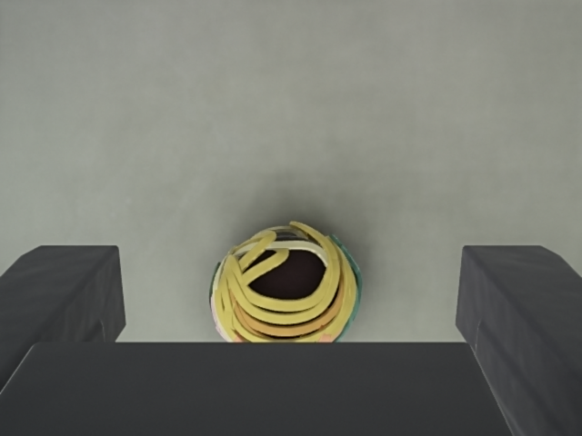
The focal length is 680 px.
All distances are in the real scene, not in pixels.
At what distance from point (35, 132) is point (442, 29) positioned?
112 millimetres

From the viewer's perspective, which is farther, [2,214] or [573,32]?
[2,214]

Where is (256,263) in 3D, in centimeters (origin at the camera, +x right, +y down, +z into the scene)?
(-0.8, 1.1, 16.0)

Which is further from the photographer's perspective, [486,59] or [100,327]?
[486,59]

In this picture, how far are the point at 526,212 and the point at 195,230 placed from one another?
0.286 feet

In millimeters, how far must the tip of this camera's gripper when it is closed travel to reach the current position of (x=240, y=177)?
57

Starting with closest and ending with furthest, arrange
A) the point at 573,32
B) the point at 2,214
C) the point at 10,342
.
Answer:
the point at 10,342
the point at 573,32
the point at 2,214

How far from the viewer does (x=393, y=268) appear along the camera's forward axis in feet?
0.588

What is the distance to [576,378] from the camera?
8.7 cm

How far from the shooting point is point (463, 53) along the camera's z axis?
17.1 cm

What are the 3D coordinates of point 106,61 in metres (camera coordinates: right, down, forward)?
(-0.049, -0.042, 0.181)

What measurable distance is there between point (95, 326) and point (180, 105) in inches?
3.15

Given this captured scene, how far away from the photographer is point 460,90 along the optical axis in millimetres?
172

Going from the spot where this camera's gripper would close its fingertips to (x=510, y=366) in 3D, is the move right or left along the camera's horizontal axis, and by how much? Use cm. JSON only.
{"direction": "right", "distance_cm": 3.5}

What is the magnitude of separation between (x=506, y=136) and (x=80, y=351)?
0.490 feet

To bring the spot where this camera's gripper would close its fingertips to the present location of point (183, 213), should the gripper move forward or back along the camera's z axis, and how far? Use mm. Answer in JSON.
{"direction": "forward", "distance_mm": 52}

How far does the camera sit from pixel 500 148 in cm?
17.3

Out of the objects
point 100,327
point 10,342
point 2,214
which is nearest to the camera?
point 10,342

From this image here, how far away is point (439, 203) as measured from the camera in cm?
17.6

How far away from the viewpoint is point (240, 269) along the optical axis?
15.6 cm

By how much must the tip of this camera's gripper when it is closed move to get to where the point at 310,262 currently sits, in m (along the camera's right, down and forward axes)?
(0.005, -0.006, 0.028)

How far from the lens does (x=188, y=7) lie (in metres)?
0.177

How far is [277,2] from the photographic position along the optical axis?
0.174m

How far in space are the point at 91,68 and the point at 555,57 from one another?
12.0cm

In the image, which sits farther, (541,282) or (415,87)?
(415,87)

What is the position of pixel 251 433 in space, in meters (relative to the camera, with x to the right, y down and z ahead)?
(-0.002, 0.011, 0.036)
